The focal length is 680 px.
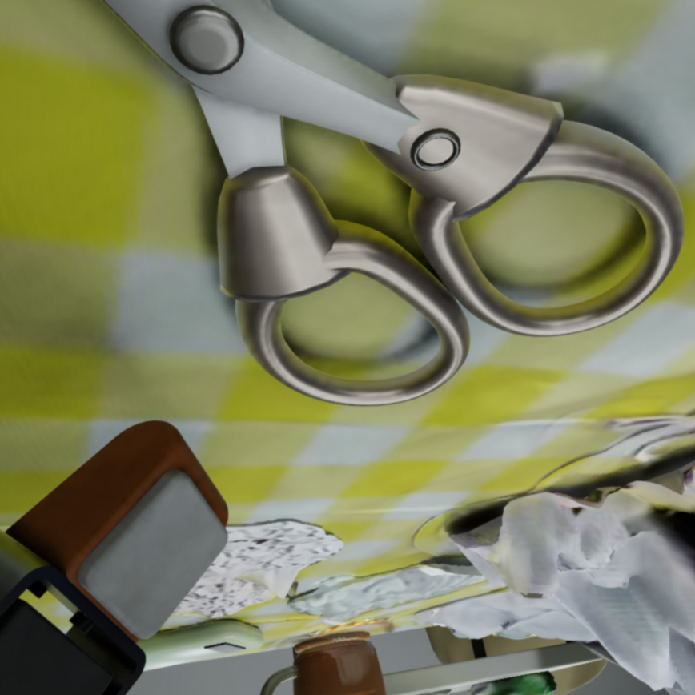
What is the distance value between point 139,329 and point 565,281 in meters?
0.085

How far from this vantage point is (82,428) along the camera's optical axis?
6.38 inches

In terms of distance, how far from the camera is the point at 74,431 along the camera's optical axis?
0.163m

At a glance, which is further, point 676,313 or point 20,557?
point 676,313

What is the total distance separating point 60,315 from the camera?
0.401 ft

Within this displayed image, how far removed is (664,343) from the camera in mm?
173

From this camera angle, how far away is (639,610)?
0.945 feet

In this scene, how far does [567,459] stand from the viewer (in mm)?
248

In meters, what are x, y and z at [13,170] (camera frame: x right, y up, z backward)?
(-0.044, 0.023, -0.093)

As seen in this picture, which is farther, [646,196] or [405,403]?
[405,403]

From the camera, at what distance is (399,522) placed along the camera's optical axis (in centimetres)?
28.6

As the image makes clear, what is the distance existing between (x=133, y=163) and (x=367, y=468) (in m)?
0.145

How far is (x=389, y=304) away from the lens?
0.448ft

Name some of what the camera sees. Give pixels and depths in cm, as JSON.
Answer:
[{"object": "brown mug", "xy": [323, 692], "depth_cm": 54.2}, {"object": "phone", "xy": [206, 640], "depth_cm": 40.9}]

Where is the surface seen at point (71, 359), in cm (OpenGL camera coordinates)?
(-5.4, -0.2, -13.5)

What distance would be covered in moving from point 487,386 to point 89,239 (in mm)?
109

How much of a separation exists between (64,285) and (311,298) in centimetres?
4.3

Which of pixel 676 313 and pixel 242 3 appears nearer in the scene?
pixel 242 3
